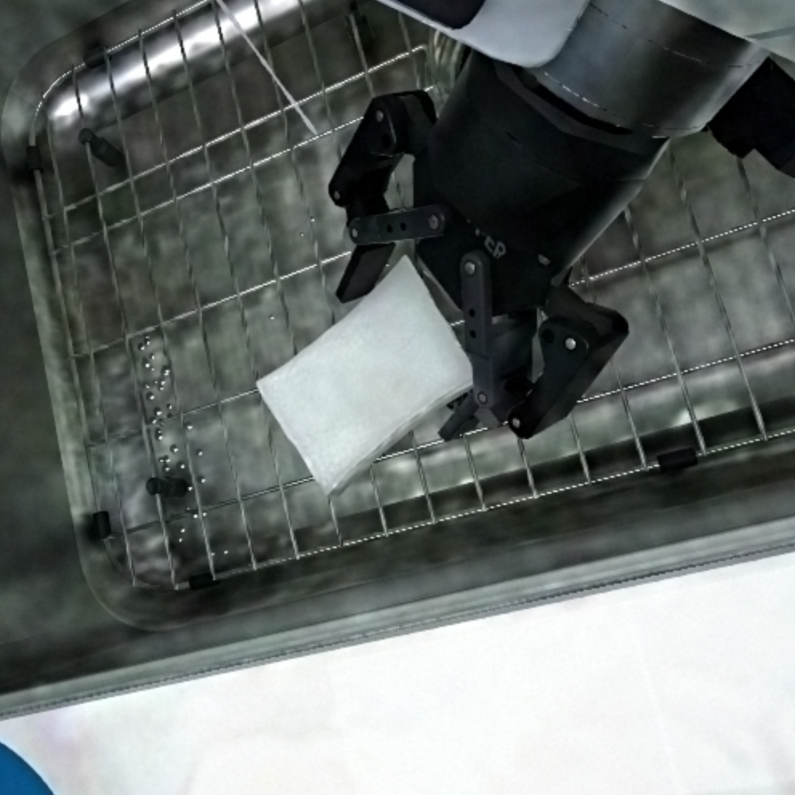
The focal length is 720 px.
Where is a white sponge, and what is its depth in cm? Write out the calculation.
Pixel: (412, 345)
Endpoints: (291, 441), (443, 317)
Size in pixels = sqrt((443 - 291)**2 + (441 - 317)**2) = 196 px
Physical size ~ 10.3 cm
Depth = focal length * physical size / size in pixels = 720 * 10.3 / 196 = 37.8 cm
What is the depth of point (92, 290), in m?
0.49
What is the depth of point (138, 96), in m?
0.50
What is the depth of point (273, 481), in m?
0.44
